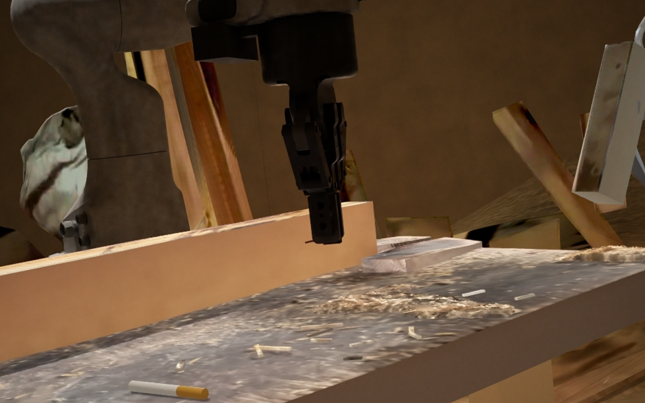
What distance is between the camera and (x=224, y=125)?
186.3cm

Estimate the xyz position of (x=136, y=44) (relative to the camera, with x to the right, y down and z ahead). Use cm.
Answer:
(-24.7, -20.9, 133.2)

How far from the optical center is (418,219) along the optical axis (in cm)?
223.7

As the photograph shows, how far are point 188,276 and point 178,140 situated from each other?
0.832 m

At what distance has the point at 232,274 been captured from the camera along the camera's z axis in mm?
1027

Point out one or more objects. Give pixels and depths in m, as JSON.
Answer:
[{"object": "wooden offcuts", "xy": [523, 135], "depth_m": 2.182}, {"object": "white electrical fixture", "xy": [628, 96], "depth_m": 0.849}, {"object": "long yellow wooden plank", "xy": [152, 287], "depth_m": 0.959}]

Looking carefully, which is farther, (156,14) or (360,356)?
(156,14)

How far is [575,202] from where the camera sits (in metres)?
2.128

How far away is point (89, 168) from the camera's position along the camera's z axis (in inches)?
52.53

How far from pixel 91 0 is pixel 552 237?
1302 millimetres

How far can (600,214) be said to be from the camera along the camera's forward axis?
6.858 feet

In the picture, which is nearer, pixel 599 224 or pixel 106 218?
pixel 106 218

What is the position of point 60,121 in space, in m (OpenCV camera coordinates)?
(-0.534, -0.163, 2.044)

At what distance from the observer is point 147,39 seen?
1331 millimetres

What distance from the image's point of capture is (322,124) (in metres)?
0.756

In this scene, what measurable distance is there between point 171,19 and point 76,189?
905mm

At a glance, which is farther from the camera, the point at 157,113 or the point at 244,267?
the point at 157,113

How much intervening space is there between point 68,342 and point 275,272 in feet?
0.825
